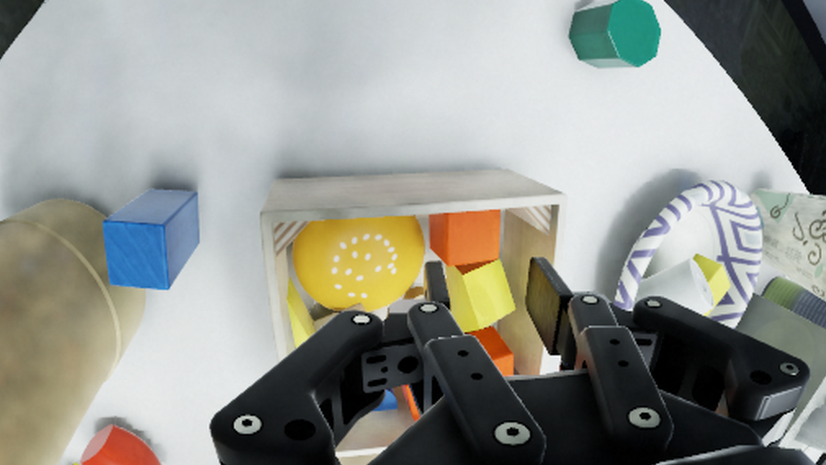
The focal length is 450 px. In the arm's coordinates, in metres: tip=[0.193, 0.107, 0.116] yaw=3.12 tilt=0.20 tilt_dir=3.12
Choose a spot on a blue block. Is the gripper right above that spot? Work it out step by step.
Blue block: at (162, 216)
Spot straight below the gripper: (447, 241)
Offset right in the picture ≈ -0.128 m
Offset up in the picture ≈ 0.022 m
Picture right, in the arm's axes = (cos(yaw), sin(yaw)) = (cos(3.12), sin(3.12)) = (-1.000, 0.022)
Picture up, in the arm's axes = (-sin(yaw), cos(yaw)) = (-0.022, -1.000)
Move = offset right · picture right + offset up · picture up = -0.128 · (-1.000, 0.022) + 0.022 · (-0.022, -1.000) = (0.128, -0.025) m
New position = tip + move = (0.193, 0.107) + (0.128, -0.025) = (0.321, 0.082) m
Length of the move = √(0.128² + (-0.025)²) = 0.130 m
Lined up (within 0.02 m)? 0.130 ≥ 0.02, so no
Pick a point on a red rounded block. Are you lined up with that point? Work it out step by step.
Red rounded block: at (123, 455)
Spot straight below the gripper: (447, 241)
Offset right in the picture ≈ -0.200 m
Offset up in the picture ≈ -0.139 m
Picture right, in the arm's axes = (cos(yaw), sin(yaw)) = (cos(3.12), sin(3.12)) = (-1.000, 0.022)
Picture up, in the arm's axes = (-sin(yaw), cos(yaw)) = (-0.022, -1.000)
Move = offset right · picture right + offset up · picture up = -0.200 · (-1.000, 0.022) + (-0.139) · (-0.022, -1.000) = (0.203, 0.135) m
New position = tip + move = (0.193, 0.107) + (0.203, 0.135) = (0.396, 0.242) m
Length of the move = √(0.203² + 0.135²) = 0.244 m
Lined up (within 0.02 m)? 0.244 ≥ 0.02, so no
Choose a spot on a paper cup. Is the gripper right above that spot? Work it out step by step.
Paper cup: at (803, 248)
Spot straight below the gripper: (447, 241)
Offset right in the picture ≈ 0.262 m
Offset up in the picture ≈ -0.024 m
Picture right, in the arm's axes = (cos(yaw), sin(yaw)) = (cos(3.12), sin(3.12)) = (-1.000, 0.022)
Picture up, in the arm's axes = (-sin(yaw), cos(yaw)) = (-0.022, -1.000)
Move = offset right · picture right + offset up · picture up = 0.262 · (-1.000, 0.022) + (-0.024) · (-0.022, -1.000) = (-0.261, 0.030) m
New position = tip + move = (0.193, 0.107) + (-0.261, 0.030) = (-0.068, 0.137) m
Length of the move = √((-0.261)² + 0.030²) = 0.263 m
Lined up (within 0.02 m)? 0.263 ≥ 0.02, so no
